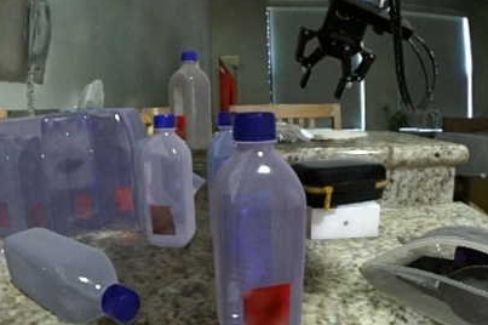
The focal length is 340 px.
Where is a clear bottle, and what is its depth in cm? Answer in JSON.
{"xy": [158, 181], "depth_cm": 42.8}
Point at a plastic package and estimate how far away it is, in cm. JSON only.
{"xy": [420, 266], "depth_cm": 32.7}
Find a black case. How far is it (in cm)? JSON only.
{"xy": [327, 183], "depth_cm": 43.7}
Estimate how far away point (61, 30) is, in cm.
112.7
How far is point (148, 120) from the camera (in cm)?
123.6
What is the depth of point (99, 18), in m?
1.429
